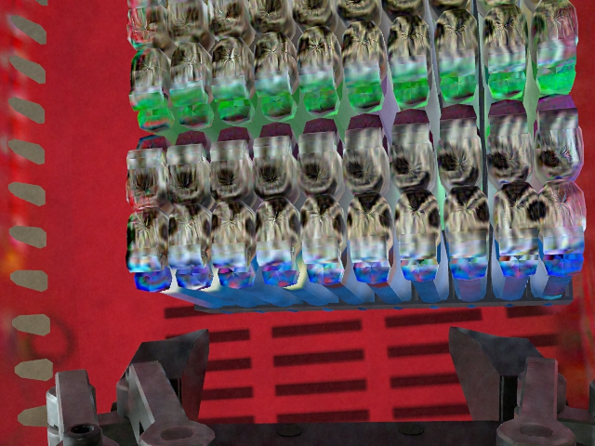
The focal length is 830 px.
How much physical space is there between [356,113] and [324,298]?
0.061 metres

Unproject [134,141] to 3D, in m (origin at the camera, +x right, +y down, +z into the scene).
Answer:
(-0.065, -0.033, 0.334)

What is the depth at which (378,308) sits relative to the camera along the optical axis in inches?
11.44

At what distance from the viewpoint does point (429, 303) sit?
0.274 metres

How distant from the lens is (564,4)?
218mm

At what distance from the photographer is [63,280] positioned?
328mm

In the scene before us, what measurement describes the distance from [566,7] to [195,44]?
0.103 m

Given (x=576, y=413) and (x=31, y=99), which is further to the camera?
(x=31, y=99)

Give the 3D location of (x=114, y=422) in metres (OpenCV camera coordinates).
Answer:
(-0.035, 0.038, 0.160)

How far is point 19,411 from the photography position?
0.292 m

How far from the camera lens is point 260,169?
0.231 metres

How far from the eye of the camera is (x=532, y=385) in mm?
140

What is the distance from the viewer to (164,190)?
0.240 meters

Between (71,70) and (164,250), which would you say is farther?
(71,70)

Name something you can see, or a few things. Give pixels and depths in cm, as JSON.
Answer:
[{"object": "blue lighter", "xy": [568, 259], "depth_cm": 21.2}]

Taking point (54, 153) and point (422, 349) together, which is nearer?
point (422, 349)

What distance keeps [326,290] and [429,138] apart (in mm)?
67

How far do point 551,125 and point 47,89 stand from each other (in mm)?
209
